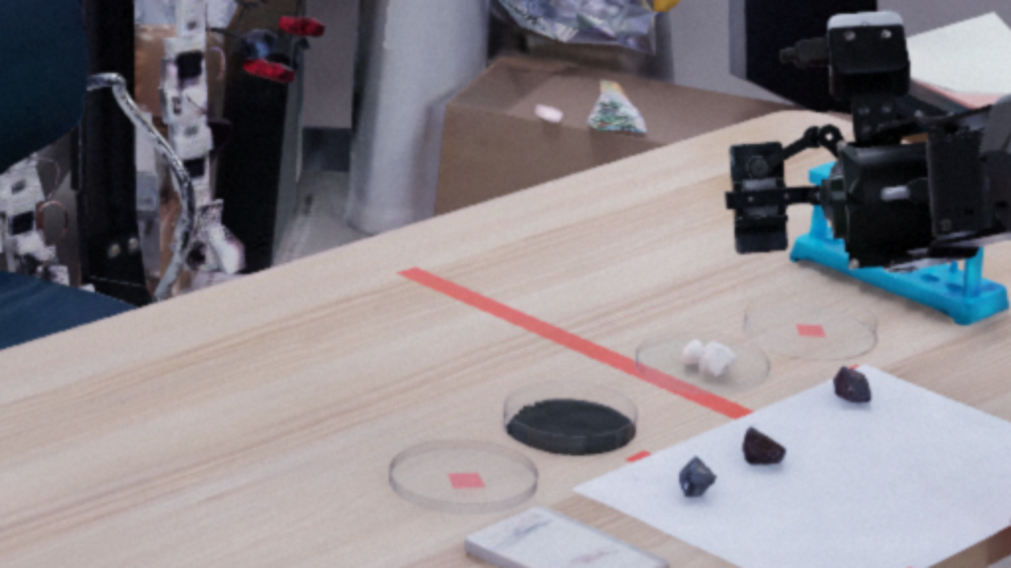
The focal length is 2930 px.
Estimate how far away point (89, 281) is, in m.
3.598
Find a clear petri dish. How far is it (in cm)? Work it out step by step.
Location: (666, 363)
Edges: (632, 362), (770, 362)
Size in the image = 770 - 632 = 138 px
Physical size ~ 9.7 cm
Distance from the camera = focal length * physical size / size in the image = 2930 * 9.7 / 138 = 205.9 cm
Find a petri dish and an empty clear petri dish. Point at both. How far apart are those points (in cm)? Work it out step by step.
Petri dish: pixel (609, 425), depth ~ 189.6 cm
Empty clear petri dish: pixel (478, 466), depth ~ 182.8 cm
Difference in the image plane ~ 8.3 cm
Depth difference = 189.6 - 182.8 = 6.8 cm
Distance = sqrt(difference in the image plane**2 + depth difference**2) = sqrt(8.3**2 + 6.8**2) = 10.7 cm
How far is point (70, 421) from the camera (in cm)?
184.8
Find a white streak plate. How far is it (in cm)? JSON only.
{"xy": [542, 539], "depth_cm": 172.6}
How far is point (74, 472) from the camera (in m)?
1.781
